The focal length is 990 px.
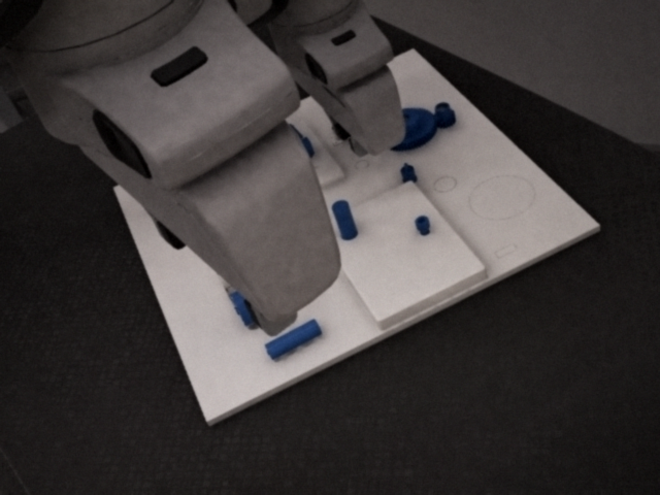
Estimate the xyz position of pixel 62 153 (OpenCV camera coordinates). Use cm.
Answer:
(-32.7, -11.5, 120.4)

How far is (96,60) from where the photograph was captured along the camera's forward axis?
1.199 feet

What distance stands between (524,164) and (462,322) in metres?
0.199

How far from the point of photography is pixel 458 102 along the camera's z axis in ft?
3.465

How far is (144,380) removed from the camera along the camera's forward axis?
89.0 cm

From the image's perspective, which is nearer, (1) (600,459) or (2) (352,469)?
(1) (600,459)

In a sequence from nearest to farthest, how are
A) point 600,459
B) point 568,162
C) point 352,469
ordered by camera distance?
point 600,459, point 352,469, point 568,162

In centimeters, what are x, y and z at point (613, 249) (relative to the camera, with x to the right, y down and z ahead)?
(24.6, 0.1, 85.6)

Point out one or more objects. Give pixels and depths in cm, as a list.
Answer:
- thin blue rod [306, 331]: 85.2 cm
- blue peg [338, 212]: 90.1 cm

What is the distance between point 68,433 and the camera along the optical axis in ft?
2.842

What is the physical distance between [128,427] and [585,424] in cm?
38.4

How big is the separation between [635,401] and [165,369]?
40.8 cm

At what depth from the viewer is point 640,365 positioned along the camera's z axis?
762 millimetres

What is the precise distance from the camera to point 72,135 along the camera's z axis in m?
0.394

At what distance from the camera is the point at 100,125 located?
0.365 metres

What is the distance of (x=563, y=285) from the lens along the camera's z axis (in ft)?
2.760

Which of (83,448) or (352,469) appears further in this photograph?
(83,448)

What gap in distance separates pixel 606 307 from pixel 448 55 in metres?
0.434
